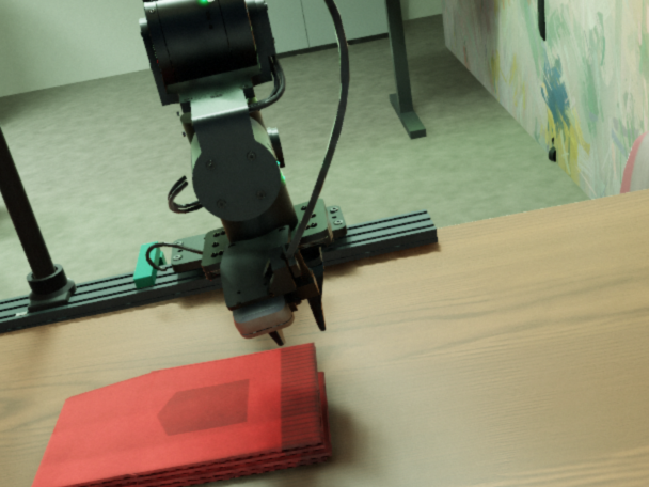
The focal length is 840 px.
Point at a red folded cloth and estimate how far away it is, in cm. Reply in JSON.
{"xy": [209, 443], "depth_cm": 67.5}
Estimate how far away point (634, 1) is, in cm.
213.4
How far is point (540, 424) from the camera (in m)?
0.656
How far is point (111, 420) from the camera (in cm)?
72.7
